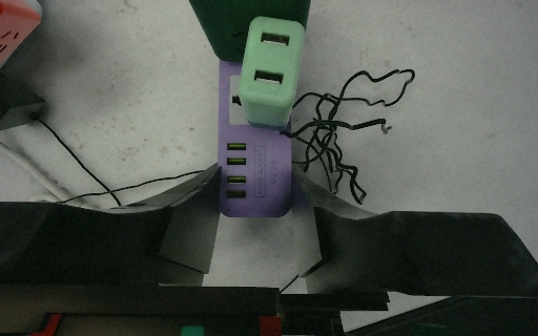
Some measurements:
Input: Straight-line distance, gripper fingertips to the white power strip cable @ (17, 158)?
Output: 23 centimeters.
